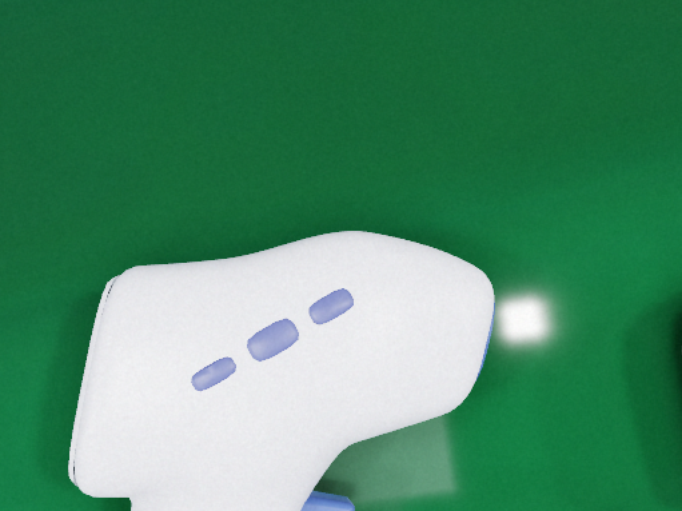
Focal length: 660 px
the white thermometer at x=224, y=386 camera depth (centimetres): 13.0
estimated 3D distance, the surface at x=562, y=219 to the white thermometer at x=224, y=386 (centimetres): 10.3
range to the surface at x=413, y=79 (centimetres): 18.6
